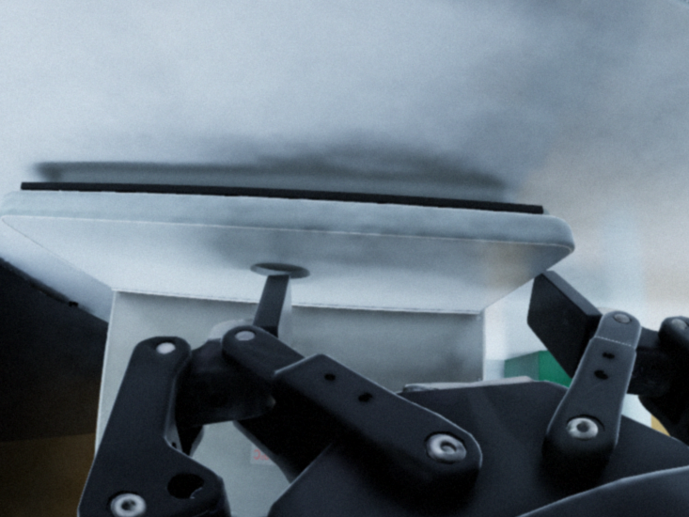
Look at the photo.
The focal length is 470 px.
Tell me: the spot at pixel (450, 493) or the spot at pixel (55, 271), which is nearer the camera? The spot at pixel (450, 493).
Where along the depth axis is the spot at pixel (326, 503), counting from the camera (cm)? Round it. 7 centimeters.
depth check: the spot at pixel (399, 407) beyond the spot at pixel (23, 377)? No.
